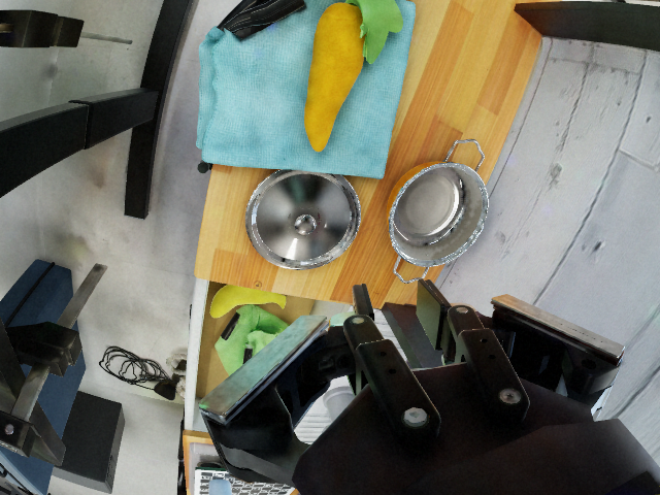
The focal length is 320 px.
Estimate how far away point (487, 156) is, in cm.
27.3
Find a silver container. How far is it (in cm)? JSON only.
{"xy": [448, 195], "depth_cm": 28.5}
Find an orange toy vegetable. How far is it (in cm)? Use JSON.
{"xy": [353, 25], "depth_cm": 16.6}
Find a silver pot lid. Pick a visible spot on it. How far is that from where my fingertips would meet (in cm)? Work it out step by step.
Where the fingertips would meet: at (391, 297), depth: about 16.7 cm
Silver pot lid: at (279, 204), depth: about 25.7 cm
Ahead = object depth - fingertip depth = 25.7 - 16.7 = 9.0 cm
Right of the fingertips: about -7.4 cm
Down from the fingertips: about -6.2 cm
Total distance = sqrt(ahead^2 + right^2 + down^2) = sqrt(9.0^2 + (-7.4)^2 + (-6.2)^2) = 13.2 cm
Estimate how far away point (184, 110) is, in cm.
68.7
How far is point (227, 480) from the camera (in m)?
0.436
